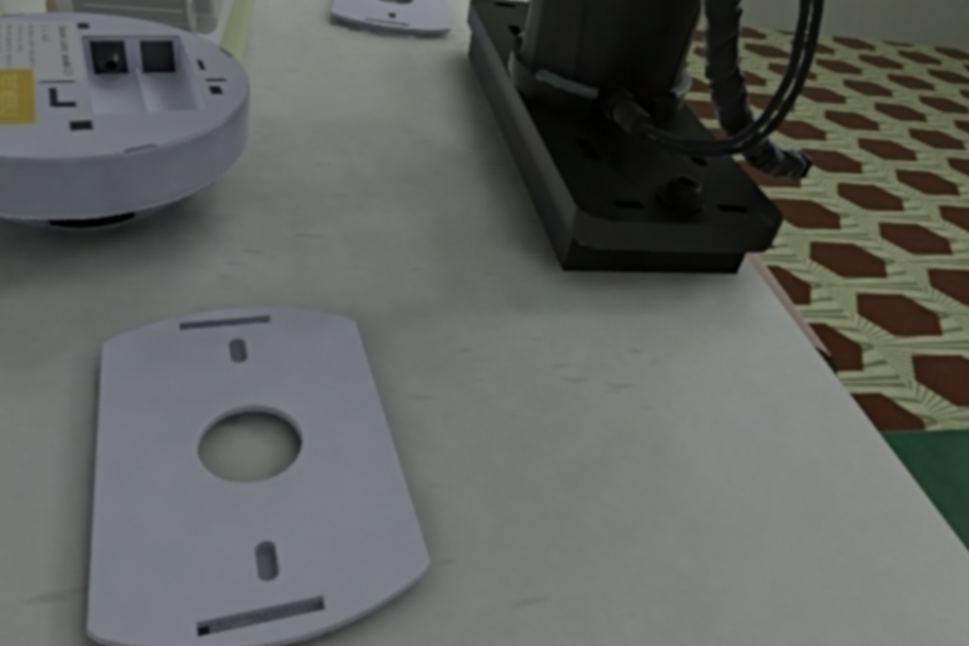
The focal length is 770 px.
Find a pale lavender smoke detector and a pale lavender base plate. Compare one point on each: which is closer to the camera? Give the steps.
Pale lavender smoke detector: at (136, 120), depth ≈ 19.8 cm
Pale lavender base plate: at (149, 468), depth ≈ 15.8 cm
Comparison: 15.8 < 19.8
Closer: pale lavender base plate
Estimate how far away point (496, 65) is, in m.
0.316
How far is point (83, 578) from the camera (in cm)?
14.2
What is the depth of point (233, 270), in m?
0.220
